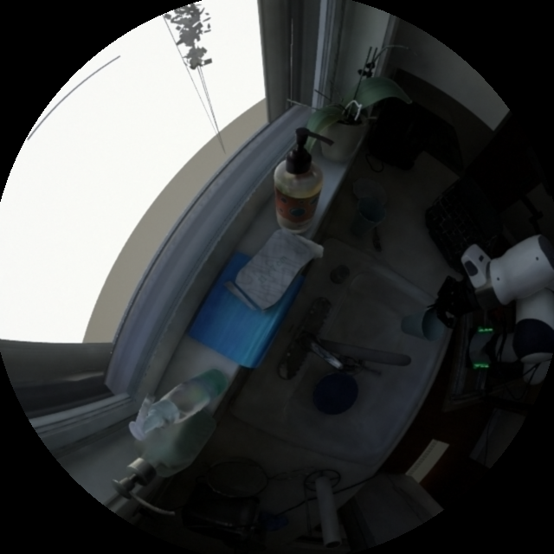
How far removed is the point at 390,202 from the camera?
0.630 metres

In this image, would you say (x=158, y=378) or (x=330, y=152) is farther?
(x=330, y=152)

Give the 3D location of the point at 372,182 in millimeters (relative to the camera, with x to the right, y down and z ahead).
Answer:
(358, -354, 621)

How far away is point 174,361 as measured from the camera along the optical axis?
0.277 meters

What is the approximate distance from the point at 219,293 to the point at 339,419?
69.8 centimetres

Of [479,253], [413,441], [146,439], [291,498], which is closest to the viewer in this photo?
[146,439]

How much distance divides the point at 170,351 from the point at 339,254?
0.508 meters

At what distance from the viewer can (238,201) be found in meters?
0.273

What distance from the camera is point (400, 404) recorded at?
483 mm

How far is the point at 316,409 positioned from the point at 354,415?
0.567 feet

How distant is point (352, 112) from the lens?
24.2 cm

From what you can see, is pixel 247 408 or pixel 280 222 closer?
pixel 280 222

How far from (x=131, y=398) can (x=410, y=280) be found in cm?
78.2

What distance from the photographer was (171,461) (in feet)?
0.409

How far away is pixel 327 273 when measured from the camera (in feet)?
1.856

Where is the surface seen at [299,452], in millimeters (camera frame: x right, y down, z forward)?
(69, 545, 441)

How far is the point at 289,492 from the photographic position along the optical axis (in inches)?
15.44
